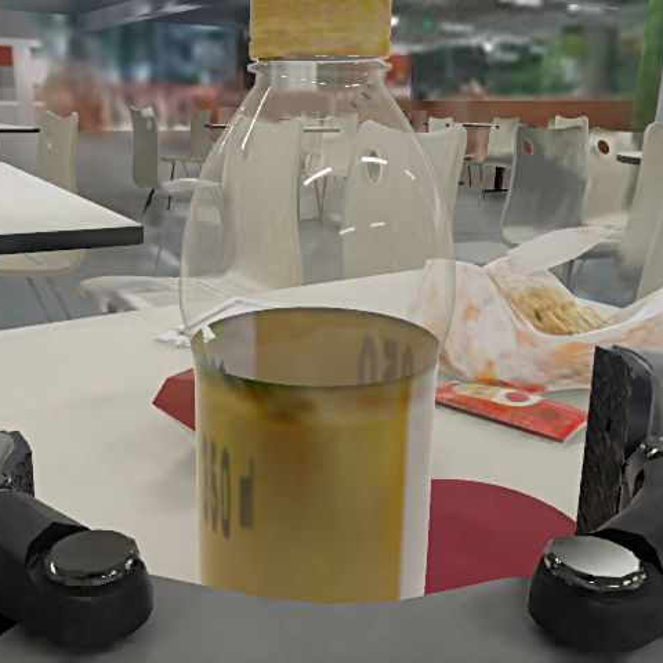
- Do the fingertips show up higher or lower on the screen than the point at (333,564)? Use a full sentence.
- The fingertips are higher in the picture.
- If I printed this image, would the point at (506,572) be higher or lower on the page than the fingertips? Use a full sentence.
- In the image, the point at (506,572) appears lower than the fingertips.
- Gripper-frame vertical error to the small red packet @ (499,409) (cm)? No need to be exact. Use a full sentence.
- The gripper's vertical error to the small red packet @ (499,409), expressed in its own frame, is 7 cm down.
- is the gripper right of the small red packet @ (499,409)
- no
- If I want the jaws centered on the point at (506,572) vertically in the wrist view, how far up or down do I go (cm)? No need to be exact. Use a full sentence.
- Seen from the wrist camera, the point at (506,572) sits off the gripper axis vertically, at 9 cm down.
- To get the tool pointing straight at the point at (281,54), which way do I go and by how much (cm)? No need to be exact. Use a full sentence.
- The end effector points straight at the point at (281,54) after shifting 0 cm to the left and 8 cm up.
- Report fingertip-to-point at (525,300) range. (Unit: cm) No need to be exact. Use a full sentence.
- From the fingertips, the distance to the point at (525,300) comes to 37 cm.
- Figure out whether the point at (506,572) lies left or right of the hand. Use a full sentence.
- Relative to my fingers, the point at (506,572) is on my right.
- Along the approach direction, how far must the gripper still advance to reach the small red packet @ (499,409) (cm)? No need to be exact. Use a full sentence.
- The axial distance from the jaws to the small red packet @ (499,409) is 23 cm.
